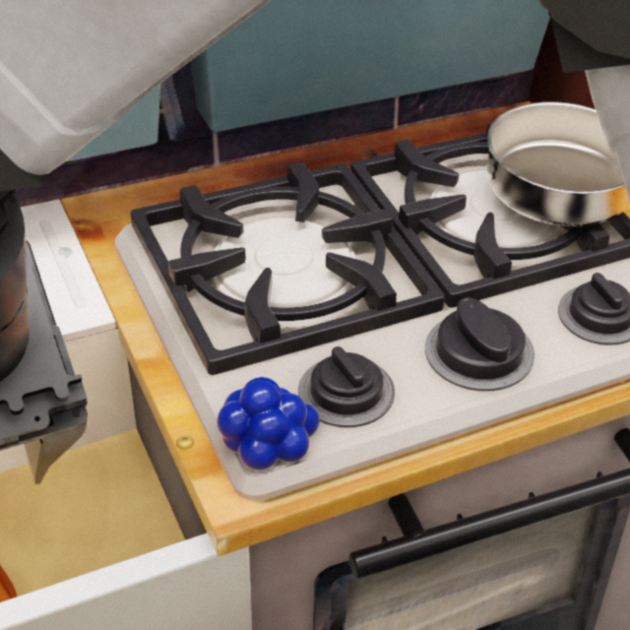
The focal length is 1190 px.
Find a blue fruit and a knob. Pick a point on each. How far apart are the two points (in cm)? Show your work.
Blue fruit: pixel (247, 422), depth ≈ 59.8 cm
Knob: pixel (356, 405), depth ≈ 62.9 cm
Offset in the image plane ≈ 5.3 cm
Depth offset = 62.9 − 59.8 = 3.1 cm
Total distance = √(offset in the image plane² + depth offset²) = √(5.3² + 3.1²) = 6.1 cm
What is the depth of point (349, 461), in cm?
62.1
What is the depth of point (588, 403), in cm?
67.7
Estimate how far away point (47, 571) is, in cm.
67.1
